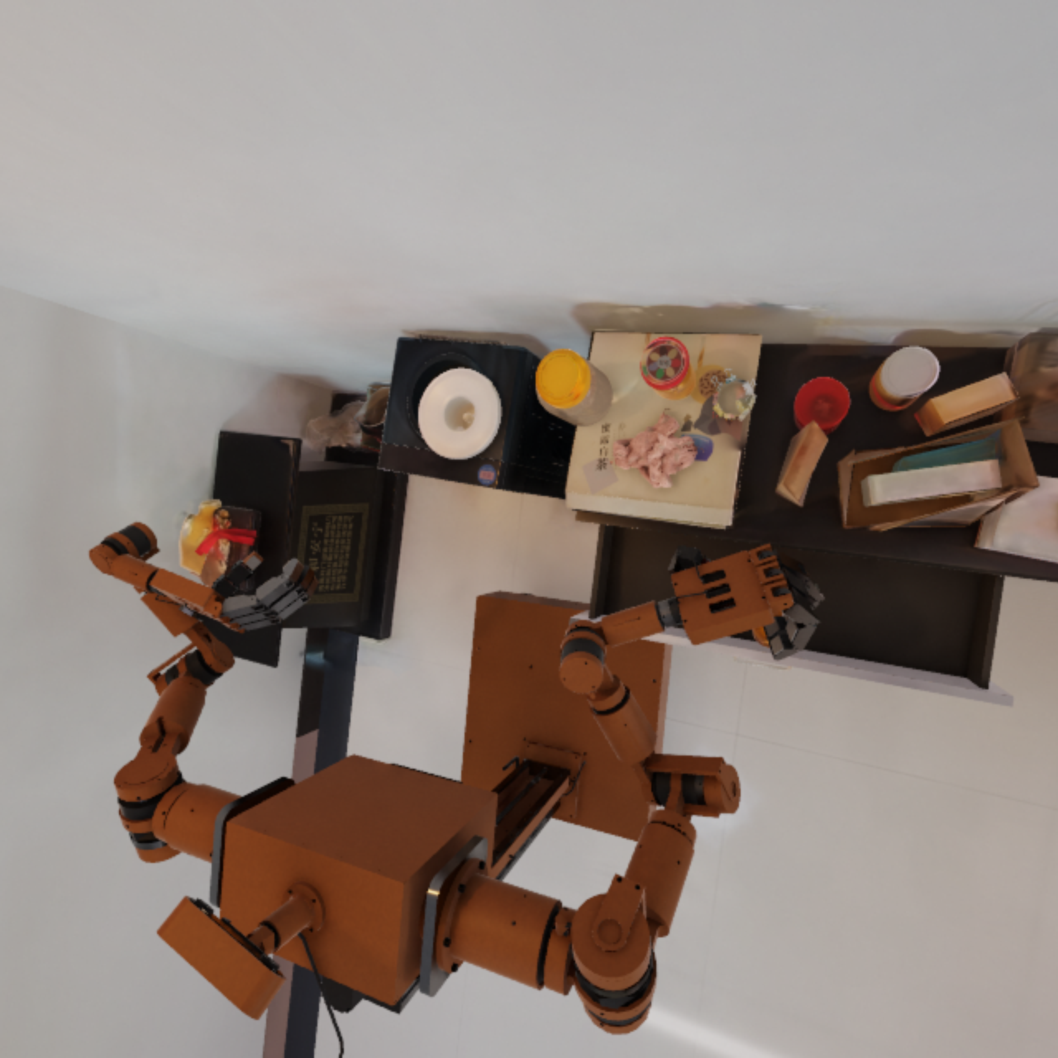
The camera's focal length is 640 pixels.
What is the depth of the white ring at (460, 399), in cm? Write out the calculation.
Actual size ≈ 17.6 cm
Edges: (459, 369), (459, 459)
Size in pixels = 459 - 369 = 90 px
Distance = focal length * actual size / size in pixels = 640 * 17.6 / 90 = 125.2 cm
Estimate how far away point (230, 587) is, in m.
1.317
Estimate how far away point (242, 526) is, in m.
1.831
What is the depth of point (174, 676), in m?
1.335
